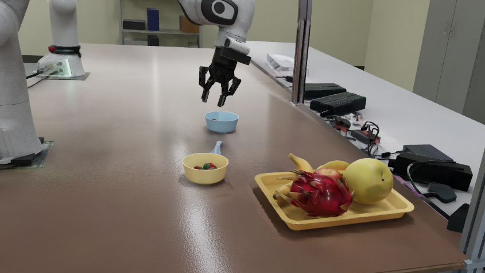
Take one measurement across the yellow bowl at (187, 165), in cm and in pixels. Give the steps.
Actual span ≈ 10.6 cm
Edge pixels: (184, 168), (226, 168)
Span in the image = 226 − 184 = 42 px
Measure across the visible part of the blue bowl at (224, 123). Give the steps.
Actual span ≈ 10.7 cm
Edge pixels: (206, 122), (237, 122)
Span in the image = 237 − 206 = 31 px
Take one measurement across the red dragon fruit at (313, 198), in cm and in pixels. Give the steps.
Actual span ≈ 9.5 cm
Edge pixels: (310, 217), (318, 174)
Span in the image = √((318 − 310)² + (217 − 174)²) = 44 px
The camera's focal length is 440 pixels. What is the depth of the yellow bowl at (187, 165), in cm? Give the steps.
Depth = focal length × actual span / span in the image = 440 × 10.6 / 42 = 111.0 cm
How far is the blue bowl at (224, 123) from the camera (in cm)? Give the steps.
Depth = focal length × actual span / span in the image = 440 × 10.7 / 31 = 151.9 cm
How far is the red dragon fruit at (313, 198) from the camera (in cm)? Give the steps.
Depth = focal length × actual span / span in the image = 440 × 9.5 / 44 = 95.0 cm
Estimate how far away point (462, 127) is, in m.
1.874
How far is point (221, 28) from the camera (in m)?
1.306
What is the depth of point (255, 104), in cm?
189.0
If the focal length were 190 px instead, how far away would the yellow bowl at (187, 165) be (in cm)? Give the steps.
Depth = focal length × actual span / span in the image = 190 × 10.6 / 42 = 48.0 cm
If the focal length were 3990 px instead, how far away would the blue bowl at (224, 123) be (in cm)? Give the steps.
Depth = focal length × actual span / span in the image = 3990 × 10.7 / 31 = 1377.2 cm
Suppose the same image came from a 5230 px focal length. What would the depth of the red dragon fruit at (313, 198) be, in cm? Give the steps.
Depth = focal length × actual span / span in the image = 5230 × 9.5 / 44 = 1129.2 cm
